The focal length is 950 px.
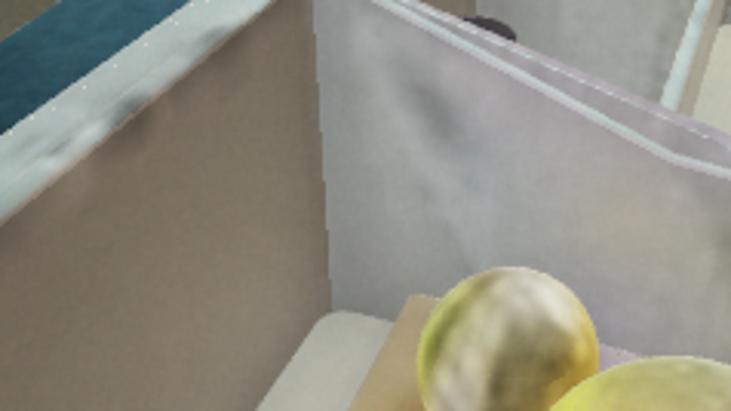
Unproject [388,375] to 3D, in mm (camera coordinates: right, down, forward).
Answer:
(3, 23, 131)

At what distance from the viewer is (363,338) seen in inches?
5.83

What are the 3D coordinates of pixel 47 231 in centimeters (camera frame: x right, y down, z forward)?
(-2.7, 0.2, 8.7)

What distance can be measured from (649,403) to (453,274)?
5.6cm

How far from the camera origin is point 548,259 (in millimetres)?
129

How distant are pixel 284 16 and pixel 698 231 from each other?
0.189 feet

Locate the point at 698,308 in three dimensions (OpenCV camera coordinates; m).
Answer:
(0.045, 0.014, 0.123)

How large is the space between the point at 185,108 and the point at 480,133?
1.51 inches

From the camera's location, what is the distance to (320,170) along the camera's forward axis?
0.443 ft

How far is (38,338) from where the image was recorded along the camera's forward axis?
0.090m

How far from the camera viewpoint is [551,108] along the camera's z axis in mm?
114

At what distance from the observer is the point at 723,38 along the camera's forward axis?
21.7 centimetres

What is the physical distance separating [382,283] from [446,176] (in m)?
0.025

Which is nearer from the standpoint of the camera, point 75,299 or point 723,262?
point 75,299

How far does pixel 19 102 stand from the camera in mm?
559

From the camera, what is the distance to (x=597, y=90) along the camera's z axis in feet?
0.364

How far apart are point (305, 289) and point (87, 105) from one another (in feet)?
0.185

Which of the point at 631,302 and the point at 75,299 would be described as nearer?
the point at 75,299

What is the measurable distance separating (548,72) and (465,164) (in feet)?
0.062

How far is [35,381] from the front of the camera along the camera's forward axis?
0.091 metres
